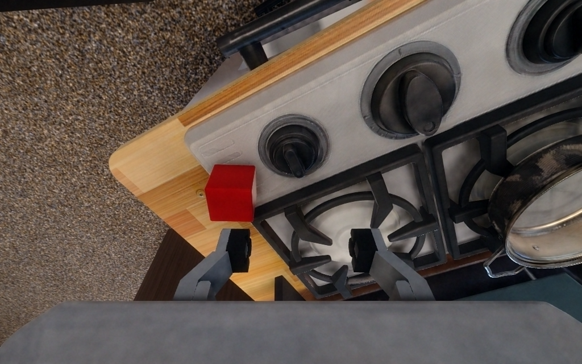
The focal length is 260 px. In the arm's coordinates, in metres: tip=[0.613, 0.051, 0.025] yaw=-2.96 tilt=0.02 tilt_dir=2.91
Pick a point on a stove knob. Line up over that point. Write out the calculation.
Stove knob: pixel (429, 89)
Going straight down, the gripper lands at: (296, 177)
Gap right in the picture ≈ 0.068 m
Gap up in the picture ≈ 0.070 m
Picture right, in the arm's axes = (cos(yaw), sin(yaw)) = (cos(-2.96), sin(-2.96)) = (-0.984, -0.181)
Picture up, in the arm's axes = (-sin(yaw), cos(yaw)) = (0.181, -0.984)
Move = gap right × picture right + gap up × picture up = 0.068 × (-0.984, -0.181) + 0.070 × (0.181, -0.984) = (-0.054, -0.081) m
Goal = tip + move = (0.613, 0.051) + (-0.054, -0.081) = (0.559, -0.030) m
Length of the move = √((-0.054)² + (-0.081)²) = 0.097 m
Lined up before the move (within 0.02 m)? 0.097 ≥ 0.02, so no
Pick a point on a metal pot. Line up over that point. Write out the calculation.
Metal pot: pixel (518, 214)
Going straight down, the gripper lands at: (296, 177)
Gap right in the picture ≈ 0.128 m
Gap up in the picture ≈ 0.006 m, after correcting for the viewing angle (in raw pixels, the point is below the landing spot)
Picture right, in the arm's axes = (cos(yaw), sin(yaw)) = (cos(-2.96), sin(-2.96)) = (-0.984, -0.181)
Picture up, in the arm's axes = (-sin(yaw), cos(yaw)) = (0.181, -0.984)
Move = gap right × picture right + gap up × picture up = 0.128 × (-0.984, -0.181) + 0.006 × (0.181, -0.984) = (-0.125, -0.029) m
Goal = tip + move = (0.613, 0.051) + (-0.125, -0.029) = (0.488, 0.022) m
Length of the move = √((-0.125)² + (-0.029)²) = 0.128 m
Lined up before the move (within 0.02 m)? 0.128 ≥ 0.02, so no
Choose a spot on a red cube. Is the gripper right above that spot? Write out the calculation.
Red cube: pixel (229, 194)
Going straight down, the gripper lands at: (296, 177)
Gap right in the picture ≈ -0.043 m
Gap up in the picture ≈ 0.008 m, after correcting for the viewing angle (in raw pixels, the point is below the landing spot)
Picture right, in the arm's axes = (cos(yaw), sin(yaw)) = (cos(-2.96), sin(-2.96)) = (-0.984, -0.181)
Picture up, in the arm's axes = (-sin(yaw), cos(yaw)) = (0.181, -0.984)
Move = gap right × picture right + gap up × picture up = -0.043 × (-0.984, -0.181) + 0.008 × (0.181, -0.984) = (0.044, 0.000) m
Goal = tip + move = (0.613, 0.051) + (0.044, 0.000) = (0.657, 0.051) m
Length of the move = √(0.044² + 0.000²) = 0.044 m
Lined up (within 0.02 m)? 0.044 ≥ 0.02, so no
